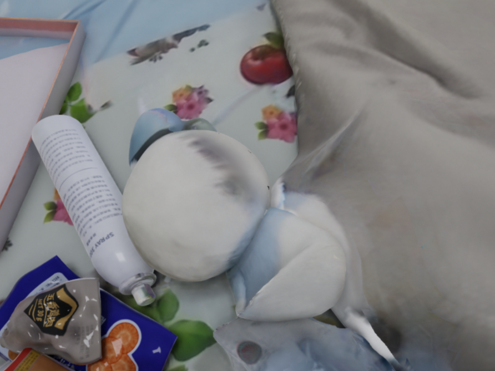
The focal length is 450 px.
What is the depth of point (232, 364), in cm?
36.2
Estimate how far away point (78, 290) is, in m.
0.373
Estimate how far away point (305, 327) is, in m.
0.328
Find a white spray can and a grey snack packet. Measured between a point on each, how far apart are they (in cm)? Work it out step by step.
White spray can: pixel (105, 225), depth ≈ 39.3 cm
Grey snack packet: pixel (76, 311), depth ≈ 36.8 cm
Difference in the image plane ≈ 7.0 cm
Depth difference = 39.3 − 36.8 = 2.5 cm
Distance = √(difference in the image plane² + depth difference²) = √(7.0² + 2.5²) = 7.4 cm
